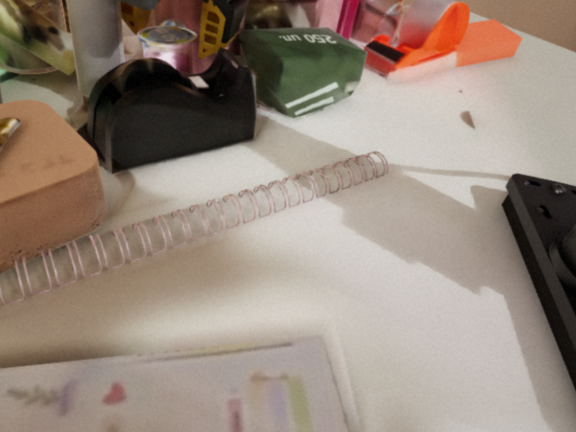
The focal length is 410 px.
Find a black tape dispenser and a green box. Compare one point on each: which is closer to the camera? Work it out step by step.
Black tape dispenser: at (169, 115), depth ≈ 30.6 cm
Green box: at (304, 66), depth ≈ 39.2 cm
Compare the depths: 30.6 < 39.2
Closer: black tape dispenser
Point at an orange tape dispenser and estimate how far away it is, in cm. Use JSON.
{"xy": [420, 42], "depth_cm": 54.7}
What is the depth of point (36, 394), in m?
0.171
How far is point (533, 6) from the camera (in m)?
1.225
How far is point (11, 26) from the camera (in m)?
0.350
